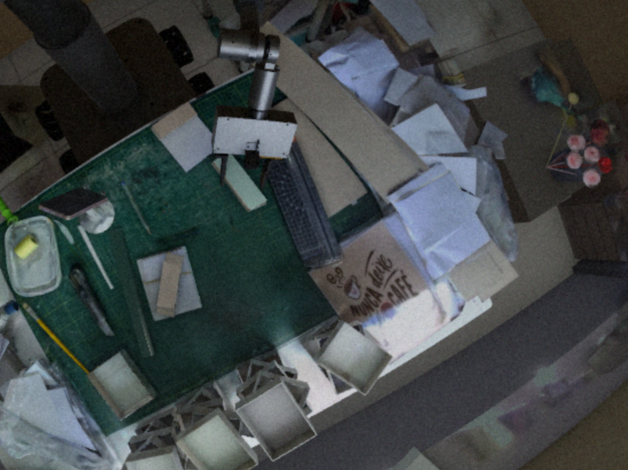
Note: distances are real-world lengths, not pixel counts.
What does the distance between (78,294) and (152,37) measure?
106.2 centimetres

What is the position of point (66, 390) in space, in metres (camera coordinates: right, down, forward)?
(-0.556, 0.341, 0.821)

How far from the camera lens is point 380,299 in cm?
98.8

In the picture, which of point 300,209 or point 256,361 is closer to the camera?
point 256,361

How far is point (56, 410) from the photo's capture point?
31.59 inches

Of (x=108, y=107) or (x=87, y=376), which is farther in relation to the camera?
(x=108, y=107)

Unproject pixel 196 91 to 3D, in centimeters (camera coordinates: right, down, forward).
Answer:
(-42.8, -56.6, 158.1)

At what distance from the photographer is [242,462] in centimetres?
78.8

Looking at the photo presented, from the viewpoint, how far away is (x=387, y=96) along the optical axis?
0.969 meters

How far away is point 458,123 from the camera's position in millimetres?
982

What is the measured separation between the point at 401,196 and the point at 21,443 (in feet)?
3.398

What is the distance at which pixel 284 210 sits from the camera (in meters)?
0.972

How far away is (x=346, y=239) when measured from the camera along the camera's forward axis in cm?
98.8

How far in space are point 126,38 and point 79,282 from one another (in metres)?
1.043

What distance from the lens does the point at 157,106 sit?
1447 mm

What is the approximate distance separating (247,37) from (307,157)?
37.6cm

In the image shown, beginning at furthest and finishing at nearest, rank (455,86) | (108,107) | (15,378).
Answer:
(108,107) → (455,86) → (15,378)
